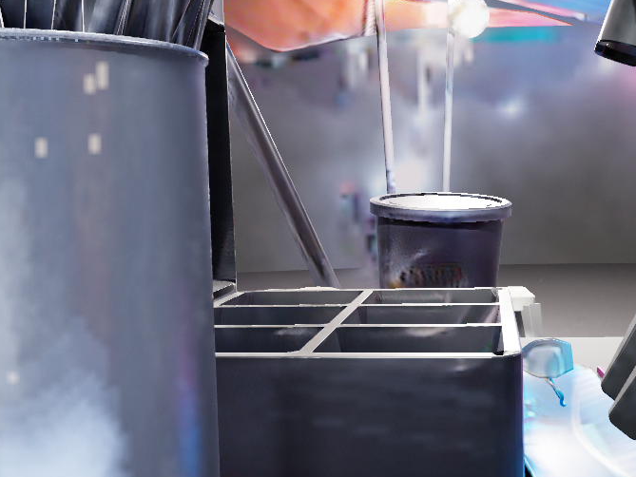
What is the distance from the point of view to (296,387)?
31.6cm

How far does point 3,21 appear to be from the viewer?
19.0 cm

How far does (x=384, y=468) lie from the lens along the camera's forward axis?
0.312m

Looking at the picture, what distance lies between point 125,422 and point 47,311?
3.2 cm

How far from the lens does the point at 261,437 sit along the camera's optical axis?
0.320m

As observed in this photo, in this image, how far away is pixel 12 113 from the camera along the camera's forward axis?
18.7 centimetres

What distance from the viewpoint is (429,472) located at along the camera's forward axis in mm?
310

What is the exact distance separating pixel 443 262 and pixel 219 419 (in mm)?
253

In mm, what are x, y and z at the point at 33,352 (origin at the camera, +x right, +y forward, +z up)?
(-60, 191, -24)

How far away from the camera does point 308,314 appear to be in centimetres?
44.2

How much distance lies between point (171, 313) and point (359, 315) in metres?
0.229

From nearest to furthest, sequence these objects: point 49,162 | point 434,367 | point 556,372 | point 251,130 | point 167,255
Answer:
1. point 49,162
2. point 167,255
3. point 434,367
4. point 556,372
5. point 251,130

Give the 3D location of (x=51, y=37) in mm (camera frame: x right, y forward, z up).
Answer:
(-55, 188, 42)

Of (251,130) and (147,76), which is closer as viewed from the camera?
(147,76)

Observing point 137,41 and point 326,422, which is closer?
point 137,41

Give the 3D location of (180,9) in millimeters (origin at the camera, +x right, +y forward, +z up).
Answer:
(-34, 219, 56)

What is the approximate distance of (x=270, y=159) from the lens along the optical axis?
73.9cm

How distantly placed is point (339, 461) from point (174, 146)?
0.150 meters

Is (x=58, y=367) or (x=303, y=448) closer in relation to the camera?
(x=58, y=367)

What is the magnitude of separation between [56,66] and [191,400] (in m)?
0.086

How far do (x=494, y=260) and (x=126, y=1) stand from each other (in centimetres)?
38.8

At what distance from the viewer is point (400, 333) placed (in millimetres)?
372

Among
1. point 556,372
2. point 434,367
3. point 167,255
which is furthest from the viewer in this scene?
point 556,372
